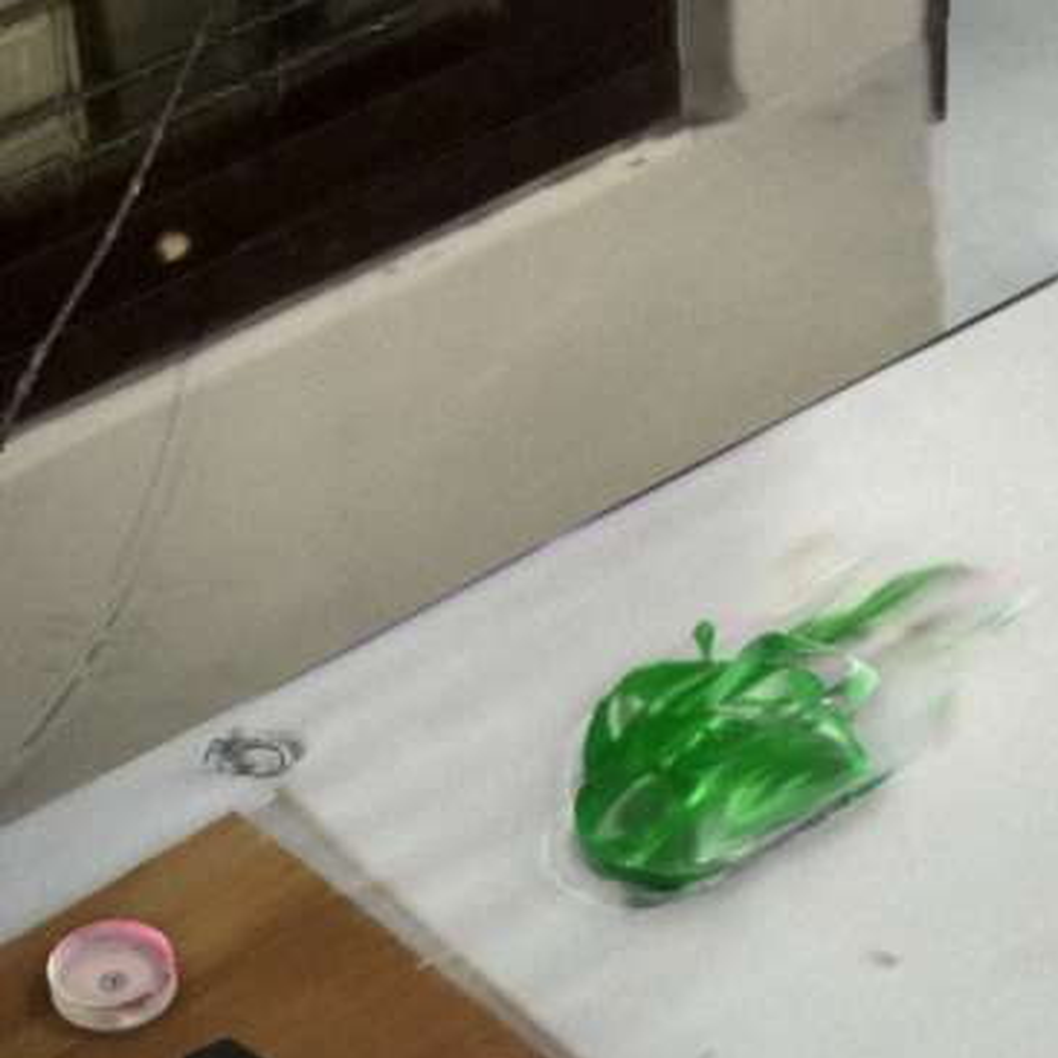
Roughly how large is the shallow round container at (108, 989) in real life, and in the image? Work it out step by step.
Real size ≈ 5.4 cm
Opposite edges: (49, 986), (173, 966)
Size in pixels = √((173 - 49)² + (986 - 966)²) = 126 px
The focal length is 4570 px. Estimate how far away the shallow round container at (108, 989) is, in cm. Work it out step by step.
Distance from the camera = focal length · real size / size in pixels = 4570 · 5.4 / 126 = 195.9 cm
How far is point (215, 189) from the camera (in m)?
2.663
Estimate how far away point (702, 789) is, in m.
1.965
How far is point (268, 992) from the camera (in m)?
1.907
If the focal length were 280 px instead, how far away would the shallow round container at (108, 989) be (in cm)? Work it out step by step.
Distance from the camera = focal length · real size / size in pixels = 280 · 5.4 / 126 = 12.0 cm
